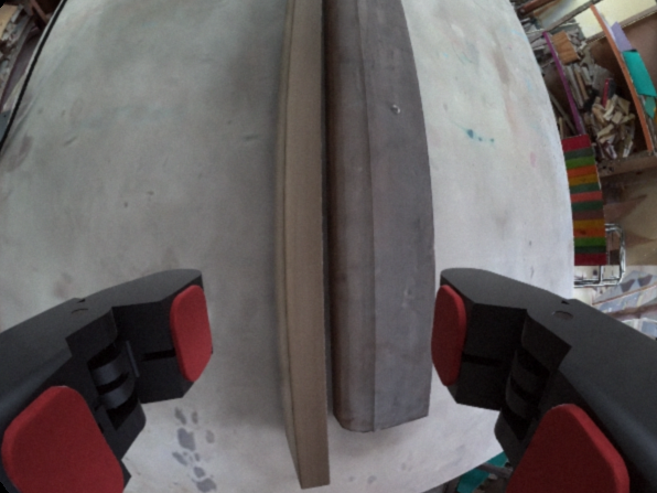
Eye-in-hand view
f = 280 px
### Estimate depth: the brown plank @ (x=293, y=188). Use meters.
0.184 meters

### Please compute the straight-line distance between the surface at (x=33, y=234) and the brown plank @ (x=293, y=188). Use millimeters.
316 millimeters

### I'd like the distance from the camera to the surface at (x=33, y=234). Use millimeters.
197 millimeters

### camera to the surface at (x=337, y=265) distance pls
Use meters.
0.262 meters

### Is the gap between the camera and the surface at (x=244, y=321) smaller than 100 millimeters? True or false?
false

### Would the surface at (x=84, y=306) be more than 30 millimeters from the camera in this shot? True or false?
true

